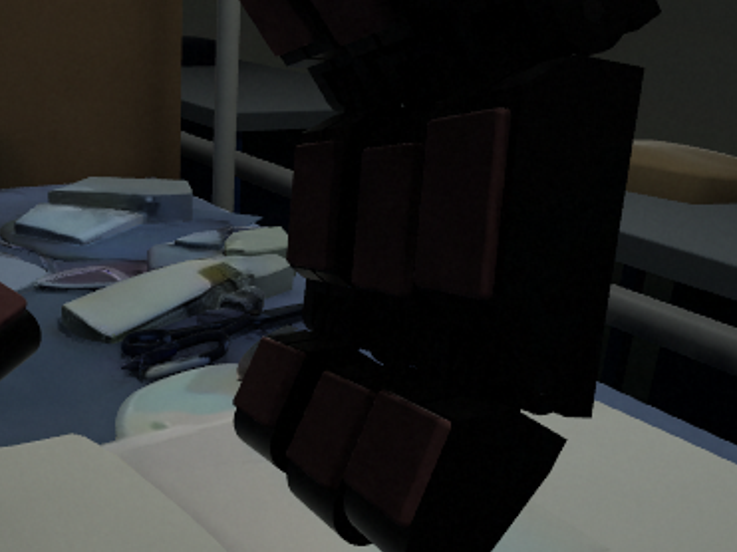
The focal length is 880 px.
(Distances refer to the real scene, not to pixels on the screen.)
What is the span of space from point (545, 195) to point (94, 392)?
0.504 metres

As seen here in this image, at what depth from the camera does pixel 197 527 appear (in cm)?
42.8

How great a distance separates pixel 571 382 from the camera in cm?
14.1

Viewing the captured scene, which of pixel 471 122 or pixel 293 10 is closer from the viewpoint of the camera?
pixel 471 122

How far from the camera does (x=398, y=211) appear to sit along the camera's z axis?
0.170 metres

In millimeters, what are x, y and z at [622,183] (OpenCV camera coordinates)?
(40, -14, 142)

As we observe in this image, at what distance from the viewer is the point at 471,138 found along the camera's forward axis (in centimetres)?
14.1

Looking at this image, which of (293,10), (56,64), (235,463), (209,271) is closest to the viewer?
(293,10)

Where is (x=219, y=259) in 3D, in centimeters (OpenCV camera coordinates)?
(-13.7, -1.5, 79.8)

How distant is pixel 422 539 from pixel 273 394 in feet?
0.230

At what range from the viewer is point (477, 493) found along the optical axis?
13.8cm

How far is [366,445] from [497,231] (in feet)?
0.145

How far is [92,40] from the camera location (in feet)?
3.686

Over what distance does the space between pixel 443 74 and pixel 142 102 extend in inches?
42.82

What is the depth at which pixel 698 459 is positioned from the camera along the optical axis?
0.565 m

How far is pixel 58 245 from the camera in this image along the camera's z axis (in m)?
0.882

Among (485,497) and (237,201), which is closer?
(485,497)

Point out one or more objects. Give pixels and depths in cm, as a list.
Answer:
- long cream block (155,308): 70.4 cm
- black scissors (217,332): 68.0 cm
